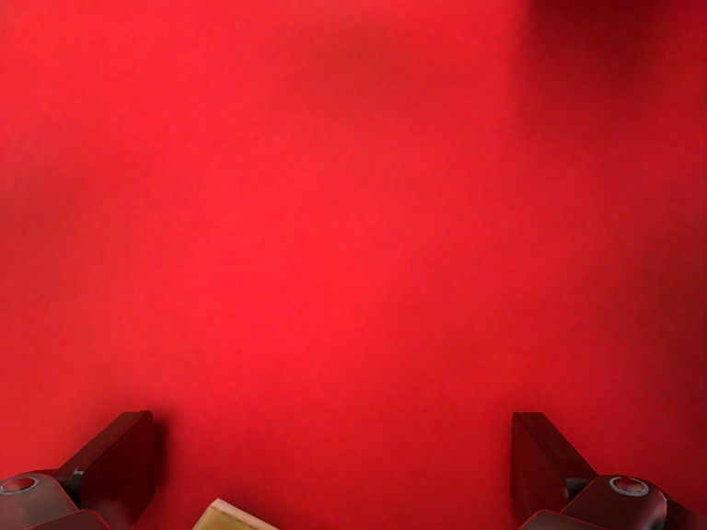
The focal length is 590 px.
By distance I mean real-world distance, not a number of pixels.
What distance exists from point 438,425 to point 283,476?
41mm

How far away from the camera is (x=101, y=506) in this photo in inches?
4.39

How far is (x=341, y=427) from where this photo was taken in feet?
0.489

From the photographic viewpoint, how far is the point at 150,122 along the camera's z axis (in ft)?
0.542

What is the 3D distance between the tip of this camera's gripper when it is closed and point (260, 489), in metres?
0.023

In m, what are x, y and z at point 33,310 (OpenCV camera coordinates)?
(-0.085, 0.012, 0.155)

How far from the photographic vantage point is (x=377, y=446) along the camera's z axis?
148mm

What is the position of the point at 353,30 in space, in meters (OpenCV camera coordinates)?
(0.000, -0.068, 0.171)

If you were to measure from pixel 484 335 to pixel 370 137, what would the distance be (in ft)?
0.206

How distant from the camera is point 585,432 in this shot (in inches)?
5.85

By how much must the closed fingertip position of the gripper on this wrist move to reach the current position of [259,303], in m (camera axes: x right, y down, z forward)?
(-0.020, -0.034, 0.001)

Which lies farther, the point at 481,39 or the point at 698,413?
the point at 481,39

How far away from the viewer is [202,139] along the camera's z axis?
0.164 metres

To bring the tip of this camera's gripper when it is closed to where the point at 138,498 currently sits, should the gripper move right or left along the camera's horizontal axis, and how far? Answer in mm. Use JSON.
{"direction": "left", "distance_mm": 42}

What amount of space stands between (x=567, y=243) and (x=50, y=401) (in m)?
0.142

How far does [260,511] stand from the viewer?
0.145 m

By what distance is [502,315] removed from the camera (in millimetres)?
154

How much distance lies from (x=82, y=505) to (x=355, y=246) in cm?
8.7

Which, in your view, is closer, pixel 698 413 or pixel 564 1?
pixel 698 413

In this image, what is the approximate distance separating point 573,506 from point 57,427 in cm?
12.4

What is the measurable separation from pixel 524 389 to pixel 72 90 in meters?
0.150

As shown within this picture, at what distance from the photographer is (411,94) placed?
0.167 metres

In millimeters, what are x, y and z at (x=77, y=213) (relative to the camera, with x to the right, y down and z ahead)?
(-75, -14, 160)

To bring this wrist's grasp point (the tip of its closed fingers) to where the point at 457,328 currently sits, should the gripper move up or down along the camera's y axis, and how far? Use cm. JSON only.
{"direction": "up", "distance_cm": 2.7}
